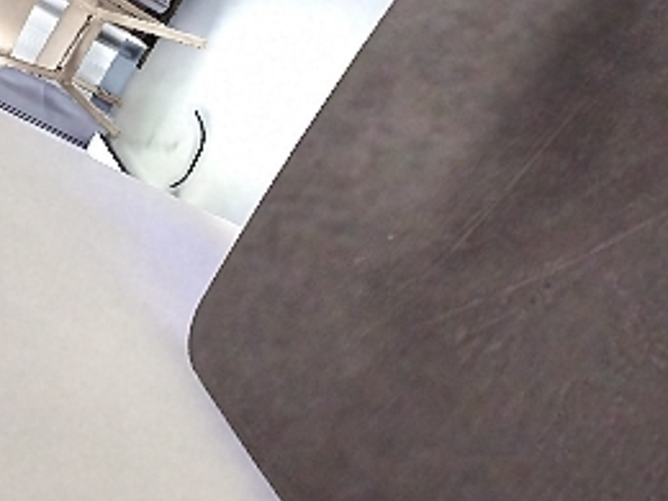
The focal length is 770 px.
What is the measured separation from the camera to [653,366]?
1.545 feet

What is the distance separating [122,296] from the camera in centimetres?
90.4

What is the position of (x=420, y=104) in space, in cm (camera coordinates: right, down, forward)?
(8.0, -13.8, 71.3)

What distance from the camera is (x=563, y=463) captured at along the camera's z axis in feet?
1.63

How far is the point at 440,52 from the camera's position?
0.72 m

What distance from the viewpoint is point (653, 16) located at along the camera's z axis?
555 mm

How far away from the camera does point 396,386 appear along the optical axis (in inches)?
24.56

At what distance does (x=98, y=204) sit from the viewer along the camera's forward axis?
45.78 inches

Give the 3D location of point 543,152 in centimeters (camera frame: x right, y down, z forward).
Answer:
(16.6, -7.8, 59.2)

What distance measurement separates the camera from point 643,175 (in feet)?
1.71

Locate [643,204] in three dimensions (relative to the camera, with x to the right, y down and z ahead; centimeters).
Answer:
(21.9, -3.2, 51.3)

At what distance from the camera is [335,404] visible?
26.27 inches
